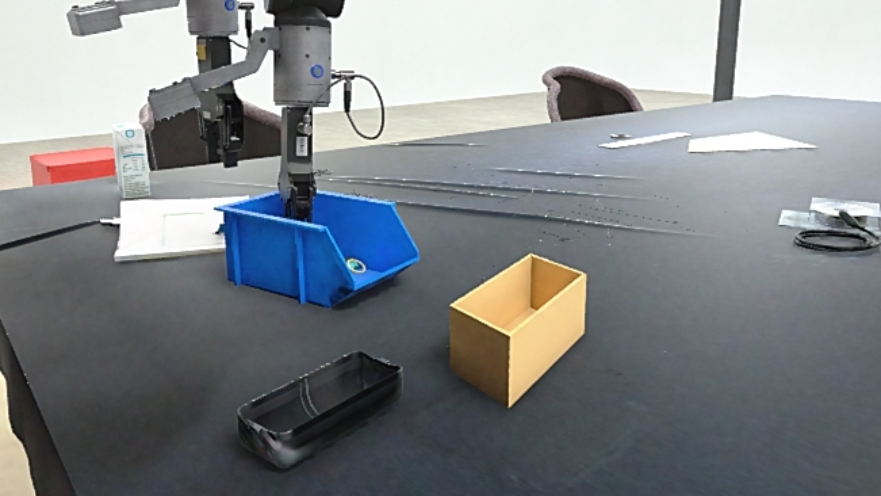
**Question:** the small cardboard box at x=512, y=344 broader than 140 millimeters
Answer in JSON.
**Answer:** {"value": false}

**Question:** In the real world, how long is the black open container at x=315, y=411, in millimetres? Answer in JSON.
**Answer:** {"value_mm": 115}

**Question:** For the white sheet at x=765, y=141 and the small cardboard box at x=512, y=344, which is farther from the camera? Answer in JSON.
**Answer:** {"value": "white sheet"}

**Question:** hey which is further back, the blue parts bin at x=261, y=241 or the black open container at x=315, y=411
Answer in JSON.
**Answer:** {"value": "blue parts bin"}

